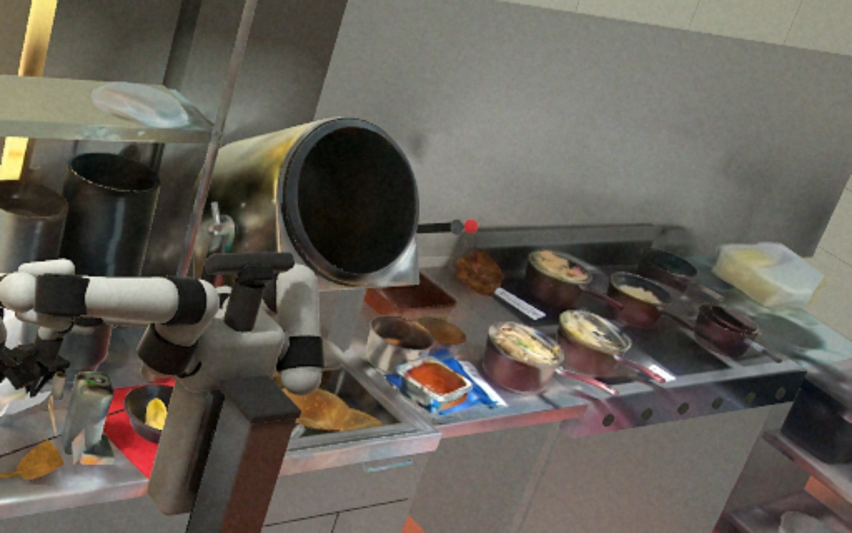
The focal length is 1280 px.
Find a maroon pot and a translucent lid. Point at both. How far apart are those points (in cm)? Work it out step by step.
Maroon pot: pixel (525, 382), depth ≈ 361.9 cm
Translucent lid: pixel (162, 110), depth ≈ 293.7 cm
Offset in the image plane ≈ 112.1 cm
Depth offset = 361.9 - 293.7 = 68.2 cm
Straight-line distance = √(offset in the image plane² + depth offset²) = √(112.1² + 68.2²) = 131.2 cm
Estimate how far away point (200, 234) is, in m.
3.245
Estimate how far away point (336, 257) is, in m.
3.375
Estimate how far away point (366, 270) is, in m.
3.223
